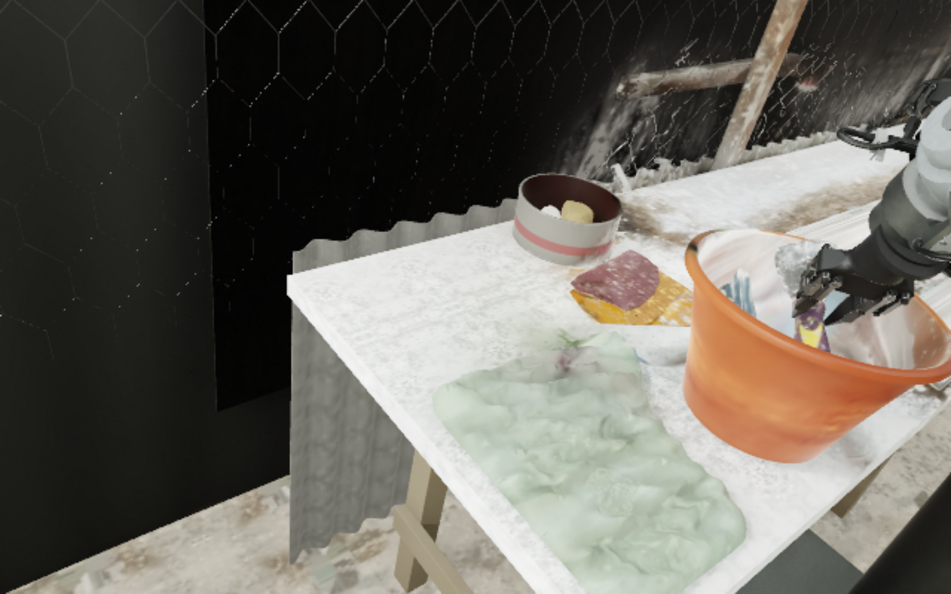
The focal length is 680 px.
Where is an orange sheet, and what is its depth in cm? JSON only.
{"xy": [660, 311], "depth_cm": 101.5}
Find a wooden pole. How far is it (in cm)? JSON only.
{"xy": [749, 98], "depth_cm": 148.0}
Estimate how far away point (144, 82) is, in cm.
102.4
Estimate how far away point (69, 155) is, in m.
1.023
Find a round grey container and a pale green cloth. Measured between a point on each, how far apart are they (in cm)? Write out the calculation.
Round grey container: at (550, 187), depth: about 117.9 cm
Pale green cloth: at (623, 496), depth: about 69.5 cm
Gap across the image: about 39.2 cm
Depth gap = 117.9 - 69.5 = 48.4 cm
Straight-line distance = sqrt(gap across the image^2 + depth gap^2) = sqrt(39.2^2 + 48.4^2) = 62.3 cm
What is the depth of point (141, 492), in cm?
147.8
